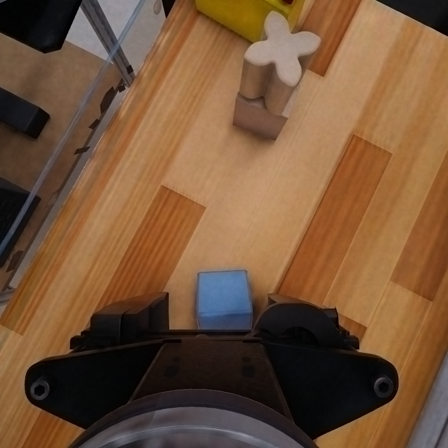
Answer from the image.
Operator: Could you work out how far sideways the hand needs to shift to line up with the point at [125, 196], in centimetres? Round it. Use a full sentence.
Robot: Laterally, the point at [125, 196] lies away from the gripper tips by 6 cm to the left.
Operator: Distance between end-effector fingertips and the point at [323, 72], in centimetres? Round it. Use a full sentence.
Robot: Measured at the fingertips, my distance to the point at [323, 72] is 16 cm.
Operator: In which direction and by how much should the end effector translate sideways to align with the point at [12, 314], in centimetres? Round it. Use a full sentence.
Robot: The lateral shift required before the jaws line up with the point at [12, 314] is 12 cm to the left.
